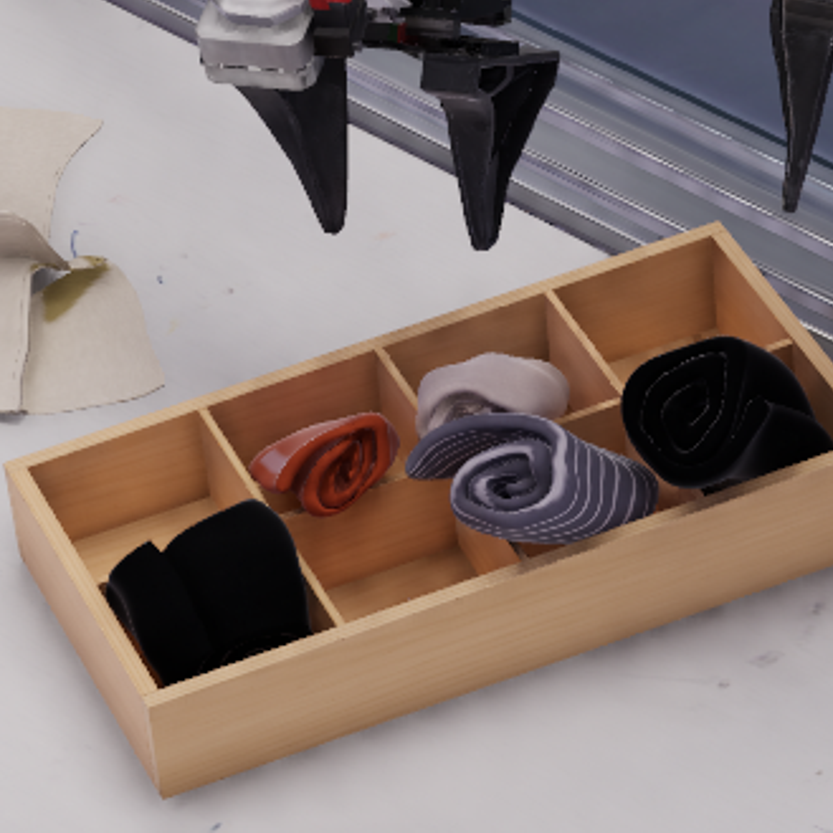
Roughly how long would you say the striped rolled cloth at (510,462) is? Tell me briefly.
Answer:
Estimated 0.08 m.
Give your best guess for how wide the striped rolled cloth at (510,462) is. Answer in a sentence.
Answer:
My estimate is 0.05 m.
